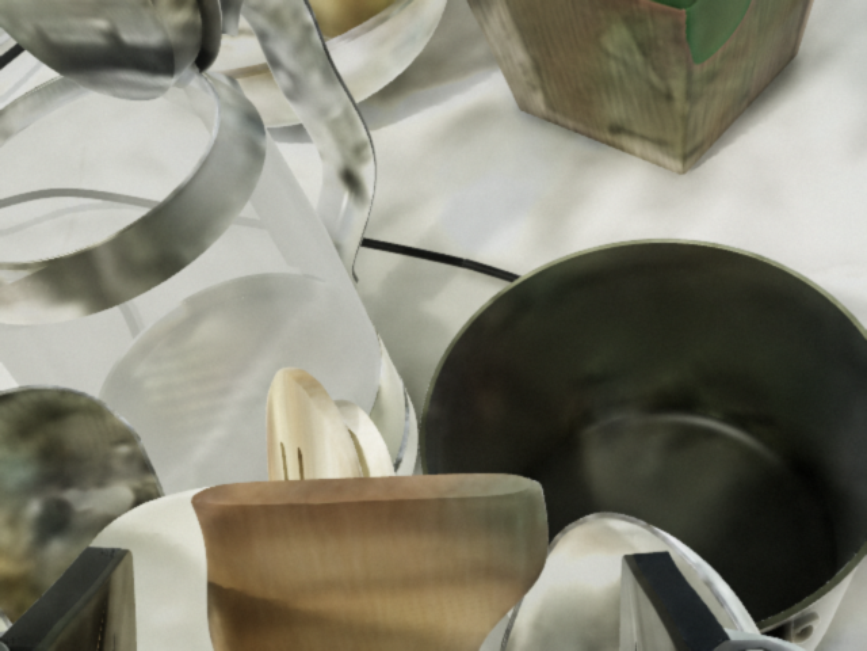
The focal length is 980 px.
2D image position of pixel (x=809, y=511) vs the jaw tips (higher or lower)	higher
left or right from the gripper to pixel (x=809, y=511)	right
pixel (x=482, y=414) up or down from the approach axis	down
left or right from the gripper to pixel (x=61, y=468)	left
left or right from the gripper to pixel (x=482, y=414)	right
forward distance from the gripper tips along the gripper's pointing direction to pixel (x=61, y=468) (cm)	10
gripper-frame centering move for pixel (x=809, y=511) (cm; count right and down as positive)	[17, 7]
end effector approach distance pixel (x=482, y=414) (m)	0.25
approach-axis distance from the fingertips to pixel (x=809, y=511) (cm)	25
